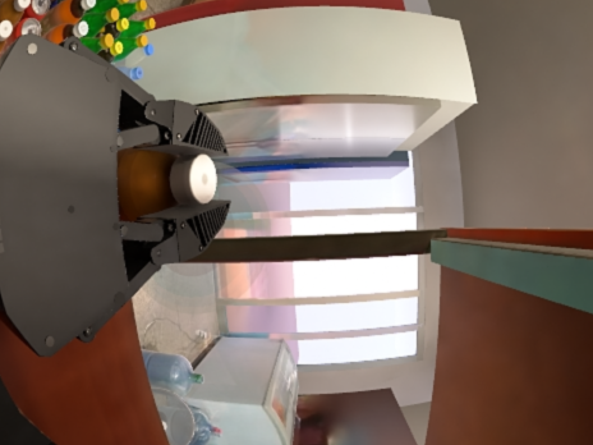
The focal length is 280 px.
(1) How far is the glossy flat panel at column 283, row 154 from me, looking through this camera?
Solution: Around 195.9 centimeters.
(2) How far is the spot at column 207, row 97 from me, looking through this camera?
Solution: Around 111.7 centimeters.
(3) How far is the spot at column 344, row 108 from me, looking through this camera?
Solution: Around 112.7 centimeters.
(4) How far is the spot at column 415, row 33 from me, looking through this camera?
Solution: Around 103.8 centimeters.
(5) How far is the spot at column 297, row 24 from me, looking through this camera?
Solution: Around 108.0 centimeters.
